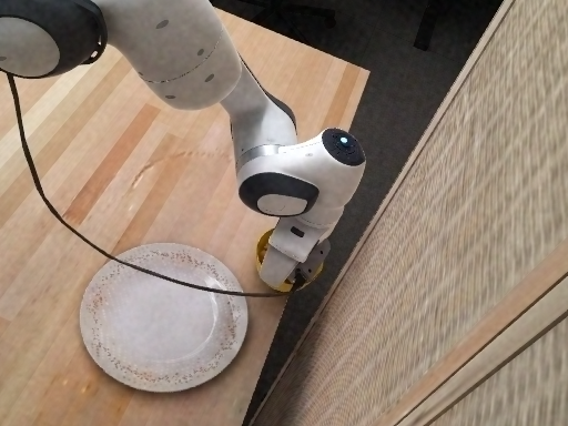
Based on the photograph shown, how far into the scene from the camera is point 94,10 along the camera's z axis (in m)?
0.56

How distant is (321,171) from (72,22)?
1.281 feet

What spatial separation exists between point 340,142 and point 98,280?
443mm

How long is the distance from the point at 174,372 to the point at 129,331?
0.10 metres

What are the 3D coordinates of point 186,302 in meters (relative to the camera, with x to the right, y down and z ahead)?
(-0.159, 0.146, 1.001)

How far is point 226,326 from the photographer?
3.224 feet

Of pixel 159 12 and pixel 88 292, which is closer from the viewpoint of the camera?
pixel 159 12

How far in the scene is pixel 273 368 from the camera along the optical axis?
1.82 metres

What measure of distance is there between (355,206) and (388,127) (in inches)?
20.18

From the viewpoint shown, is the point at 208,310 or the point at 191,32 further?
the point at 208,310

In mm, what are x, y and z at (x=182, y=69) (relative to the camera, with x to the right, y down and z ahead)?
(-106, -150, 638)

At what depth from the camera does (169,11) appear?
1.957 feet

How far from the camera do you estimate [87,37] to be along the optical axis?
56.4 centimetres

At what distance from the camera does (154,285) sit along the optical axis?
1004 millimetres

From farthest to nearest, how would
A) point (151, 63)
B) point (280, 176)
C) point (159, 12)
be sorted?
1. point (280, 176)
2. point (151, 63)
3. point (159, 12)

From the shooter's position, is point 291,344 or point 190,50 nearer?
point 190,50

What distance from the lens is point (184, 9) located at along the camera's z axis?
606mm

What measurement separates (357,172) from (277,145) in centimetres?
11.7

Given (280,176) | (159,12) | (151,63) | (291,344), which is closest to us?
(159,12)

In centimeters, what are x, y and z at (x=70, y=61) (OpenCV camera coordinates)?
(-19.9, -14.1, 57.0)

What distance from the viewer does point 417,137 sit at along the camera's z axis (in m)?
2.64

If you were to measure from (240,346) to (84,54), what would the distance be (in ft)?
1.76

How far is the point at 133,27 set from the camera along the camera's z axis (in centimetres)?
59.8
